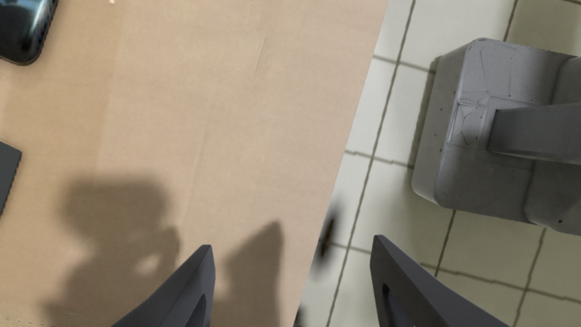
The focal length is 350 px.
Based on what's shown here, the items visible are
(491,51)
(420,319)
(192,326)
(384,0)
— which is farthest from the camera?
(491,51)

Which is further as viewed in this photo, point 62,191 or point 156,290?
point 62,191

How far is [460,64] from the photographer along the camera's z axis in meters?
1.014

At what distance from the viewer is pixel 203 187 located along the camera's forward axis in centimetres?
19.7

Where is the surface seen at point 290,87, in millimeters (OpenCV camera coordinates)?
(0, -42, 191)

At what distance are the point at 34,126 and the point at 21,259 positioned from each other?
0.076 meters

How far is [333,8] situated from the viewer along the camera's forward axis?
18.7cm

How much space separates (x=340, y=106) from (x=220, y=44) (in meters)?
0.072

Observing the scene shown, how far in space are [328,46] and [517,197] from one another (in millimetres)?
1086

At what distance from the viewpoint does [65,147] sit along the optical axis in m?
0.194

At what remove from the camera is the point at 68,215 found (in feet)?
0.649

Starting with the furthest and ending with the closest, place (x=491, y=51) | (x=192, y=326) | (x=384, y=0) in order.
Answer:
(x=491, y=51)
(x=384, y=0)
(x=192, y=326)

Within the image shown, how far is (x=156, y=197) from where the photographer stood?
0.647 ft

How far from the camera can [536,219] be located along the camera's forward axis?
0.996 m

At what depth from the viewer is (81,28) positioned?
18.8cm

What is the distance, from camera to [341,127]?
194 millimetres

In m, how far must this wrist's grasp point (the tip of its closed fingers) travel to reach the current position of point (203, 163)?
0.098

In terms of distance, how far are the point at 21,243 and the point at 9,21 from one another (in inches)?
4.72

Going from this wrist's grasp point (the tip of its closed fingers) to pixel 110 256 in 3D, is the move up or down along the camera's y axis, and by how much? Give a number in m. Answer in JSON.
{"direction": "down", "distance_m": 0.023}

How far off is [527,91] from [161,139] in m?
1.126

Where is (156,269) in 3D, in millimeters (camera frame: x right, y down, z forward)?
(-77, 61, 201)

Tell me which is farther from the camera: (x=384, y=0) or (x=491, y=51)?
(x=491, y=51)

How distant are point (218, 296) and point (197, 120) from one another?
0.333 ft

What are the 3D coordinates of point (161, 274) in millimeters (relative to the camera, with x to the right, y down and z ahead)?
(-74, 64, 201)

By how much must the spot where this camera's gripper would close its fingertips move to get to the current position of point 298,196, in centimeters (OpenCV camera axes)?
(0.4, -1.1, 8.1)

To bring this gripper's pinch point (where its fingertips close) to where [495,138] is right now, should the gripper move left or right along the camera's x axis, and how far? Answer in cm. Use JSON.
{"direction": "right", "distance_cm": 57.8}

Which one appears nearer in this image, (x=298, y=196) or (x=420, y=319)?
(x=420, y=319)
